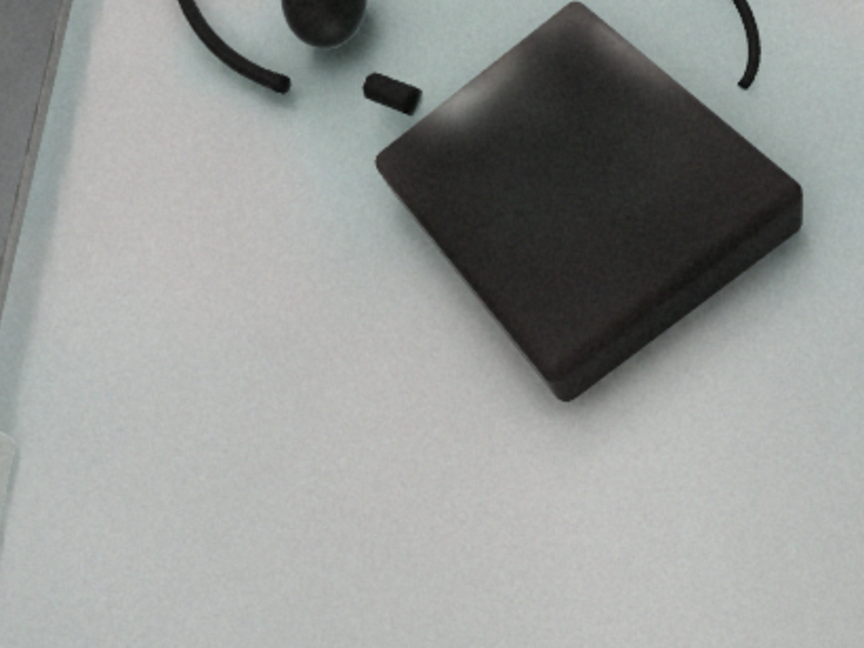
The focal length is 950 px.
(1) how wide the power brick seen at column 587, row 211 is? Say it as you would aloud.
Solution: Eighty millimetres
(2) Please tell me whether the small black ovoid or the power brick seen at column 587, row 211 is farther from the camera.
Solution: The small black ovoid
